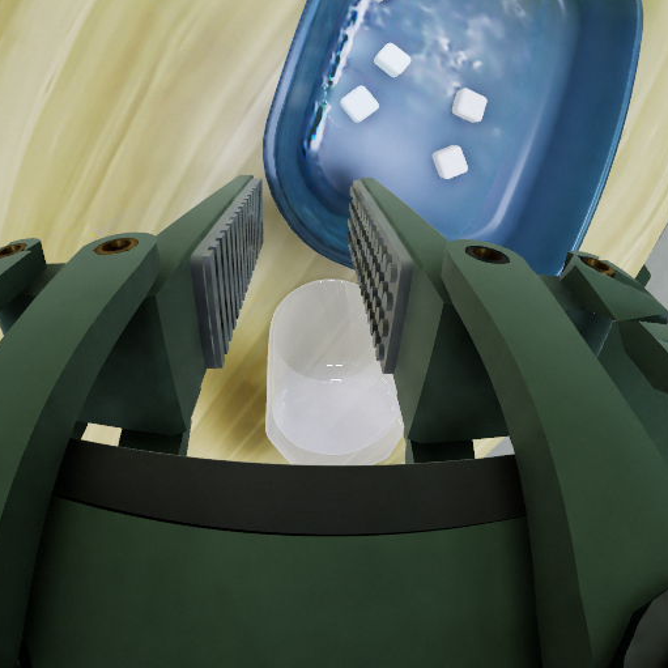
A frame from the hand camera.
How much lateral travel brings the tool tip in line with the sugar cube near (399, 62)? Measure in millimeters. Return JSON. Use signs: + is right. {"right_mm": 48}
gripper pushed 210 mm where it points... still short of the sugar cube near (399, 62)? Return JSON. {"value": false}
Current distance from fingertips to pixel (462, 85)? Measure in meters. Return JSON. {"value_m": 0.150}
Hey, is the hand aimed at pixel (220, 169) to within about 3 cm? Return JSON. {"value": false}
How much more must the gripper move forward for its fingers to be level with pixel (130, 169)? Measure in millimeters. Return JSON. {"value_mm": 104}
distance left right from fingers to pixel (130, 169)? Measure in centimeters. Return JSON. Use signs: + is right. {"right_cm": -11.1}
